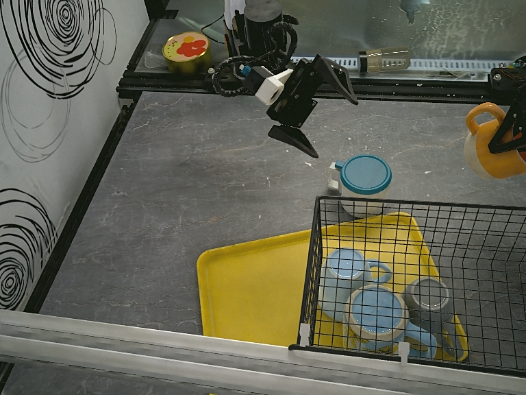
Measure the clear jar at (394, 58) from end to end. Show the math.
Physical size ≈ 5.9 cm
Edges: (382, 60), (410, 57)
Size in pixels = √((410 − 382)² + (60 − 57)²) = 28 px
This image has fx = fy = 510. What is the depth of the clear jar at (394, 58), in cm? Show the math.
Depth = focal length × physical size / size in pixels = 510 × 5.9 / 28 = 107.5 cm
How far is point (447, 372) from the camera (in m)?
0.315
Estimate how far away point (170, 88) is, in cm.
117.0
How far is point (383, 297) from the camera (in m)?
0.679
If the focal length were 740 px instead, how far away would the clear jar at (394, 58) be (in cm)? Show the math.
Depth = focal length × physical size / size in pixels = 740 × 5.9 / 28 = 155.9 cm
